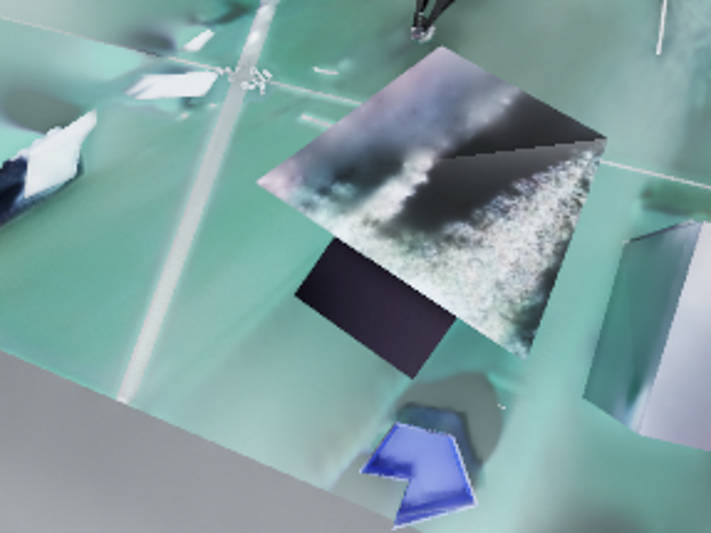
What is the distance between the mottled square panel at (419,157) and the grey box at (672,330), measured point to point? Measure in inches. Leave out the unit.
12.7
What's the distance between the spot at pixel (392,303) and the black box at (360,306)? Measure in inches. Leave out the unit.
1.5
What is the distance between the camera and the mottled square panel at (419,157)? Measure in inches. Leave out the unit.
37.5
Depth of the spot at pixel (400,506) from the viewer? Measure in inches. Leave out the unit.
50.1
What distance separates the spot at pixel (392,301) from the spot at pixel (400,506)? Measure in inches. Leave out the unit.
17.8
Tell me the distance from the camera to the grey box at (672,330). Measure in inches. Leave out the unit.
36.9
